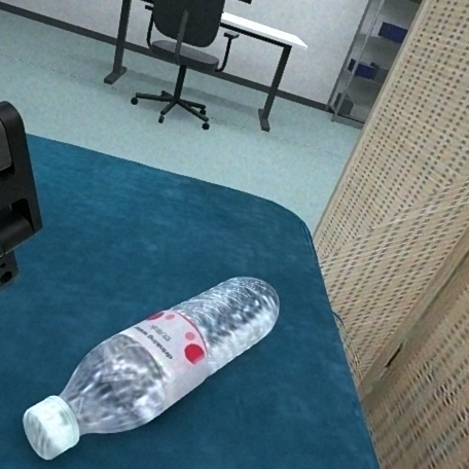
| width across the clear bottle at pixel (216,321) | 5.9 centimetres. |
